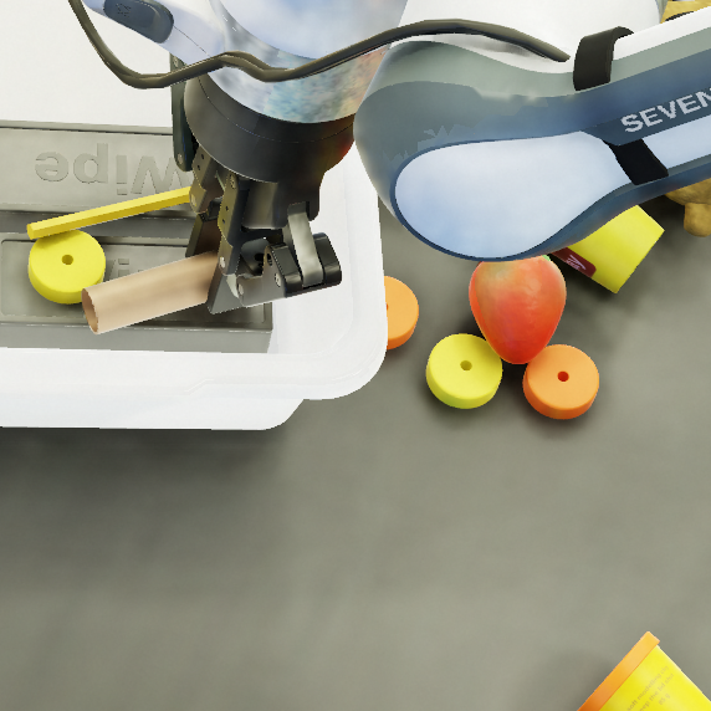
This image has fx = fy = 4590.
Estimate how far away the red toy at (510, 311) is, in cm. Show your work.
True size ≈ 4.1 cm
Opposite edges: (473, 315), (564, 306)
Size in pixels = sqrt((564 - 473)^2 + (315 - 306)^2) = 91 px
Depth = focal length * true size / size in pixels = 4590 * 4.1 / 91 = 206.8 cm
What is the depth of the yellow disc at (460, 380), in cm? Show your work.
True size ≈ 3.5 cm
Opposite edges: (452, 406), (476, 335)
Size in pixels = sqrt((476 - 452)^2 + (406 - 335)^2) = 75 px
Depth = focal length * true size / size in pixels = 4590 * 3.5 / 75 = 214.2 cm
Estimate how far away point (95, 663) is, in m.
2.006
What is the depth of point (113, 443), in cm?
205.5
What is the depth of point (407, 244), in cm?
212.3
